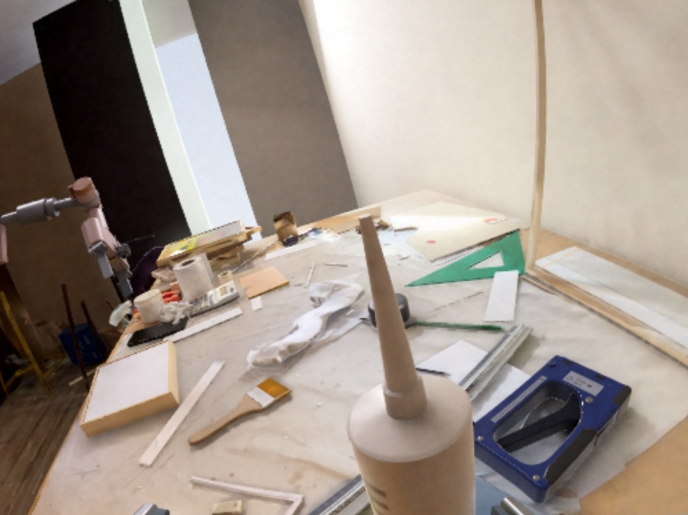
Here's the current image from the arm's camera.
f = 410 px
[request] Could you estimate how far the white rectangular panel at <146, 369> is from the camera?
(A) 21.4 cm
(B) 37.6 cm
(C) 66.2 cm
[reply] C
[request] depth of the white crumpled cloth at <312, 322>
(A) 154.2 cm
(B) 71.4 cm
[reply] B
[request] Could you estimate how far the cream board at <434, 227> is from the camera?
(A) 54.7 cm
(B) 28.3 cm
(C) 14.7 cm
(D) 105.6 cm
[reply] D
[request] Does the white caulk tube at <403, 424> fall at a range of less than 40 cm from the camera?
(A) Yes
(B) No
[reply] A
[request] Is the green set square at <508, 254> nearer the camera than the blue staple gun at <586, 387> is?
(A) No
(B) Yes
[reply] A
[request] What is the depth value of the spot at <669, 332>?
(A) 42.2 cm
(B) 23.9 cm
[reply] A
[request] Depth of the spot at <514, 467> from the viewer?
(A) 48.3 cm
(B) 31.0 cm
[reply] B
